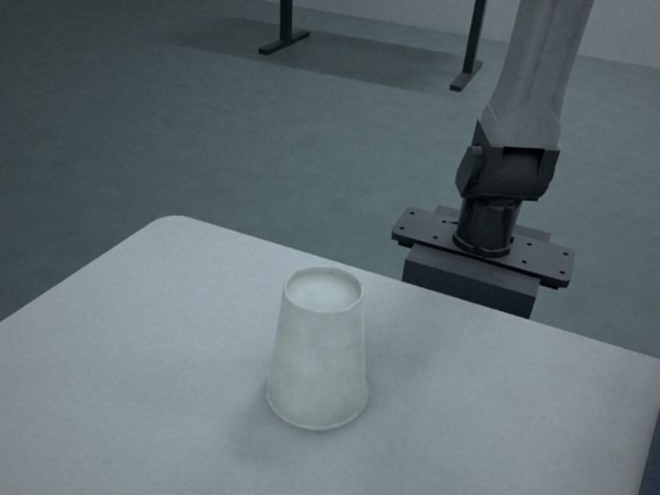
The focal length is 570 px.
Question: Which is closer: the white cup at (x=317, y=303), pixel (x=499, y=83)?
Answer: The white cup at (x=317, y=303)

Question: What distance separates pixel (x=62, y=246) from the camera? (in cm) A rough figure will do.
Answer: 184 cm

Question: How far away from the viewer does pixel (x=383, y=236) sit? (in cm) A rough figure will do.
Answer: 200 cm

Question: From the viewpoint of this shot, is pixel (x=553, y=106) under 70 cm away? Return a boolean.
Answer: True

